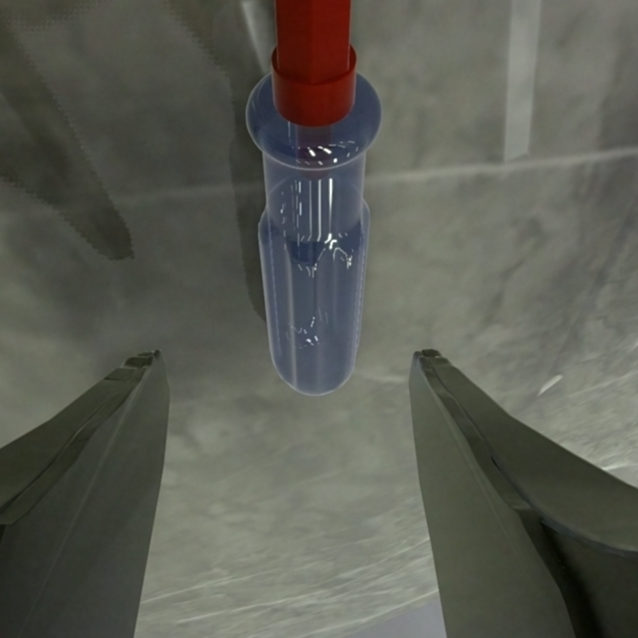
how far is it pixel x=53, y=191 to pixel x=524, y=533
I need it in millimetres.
Roughly 92 millimeters.
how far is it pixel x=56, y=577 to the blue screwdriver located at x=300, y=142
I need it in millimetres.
Roughly 67 millimeters.
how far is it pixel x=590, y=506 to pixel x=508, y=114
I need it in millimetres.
Roughly 93 millimeters.
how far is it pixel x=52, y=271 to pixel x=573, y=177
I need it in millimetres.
Roughly 113 millimeters.
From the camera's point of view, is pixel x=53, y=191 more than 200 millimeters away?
nope
